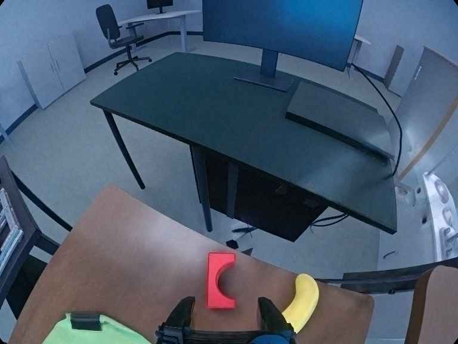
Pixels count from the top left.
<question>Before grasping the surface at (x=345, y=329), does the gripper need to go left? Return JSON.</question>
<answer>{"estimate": false}</answer>
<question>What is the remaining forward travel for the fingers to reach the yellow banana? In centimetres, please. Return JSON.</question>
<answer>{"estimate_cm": 1.1}</answer>
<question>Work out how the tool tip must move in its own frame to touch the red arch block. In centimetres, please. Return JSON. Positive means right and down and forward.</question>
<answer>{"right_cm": -0.2, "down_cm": -3.1, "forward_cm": 4.3}</answer>
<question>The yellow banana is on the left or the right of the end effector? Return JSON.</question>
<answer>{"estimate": "right"}</answer>
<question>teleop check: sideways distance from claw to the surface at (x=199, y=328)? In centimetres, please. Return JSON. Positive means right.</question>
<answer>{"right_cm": -3.0}</answer>
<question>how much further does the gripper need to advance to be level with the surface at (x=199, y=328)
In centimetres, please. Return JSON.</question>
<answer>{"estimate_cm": 2.3}</answer>
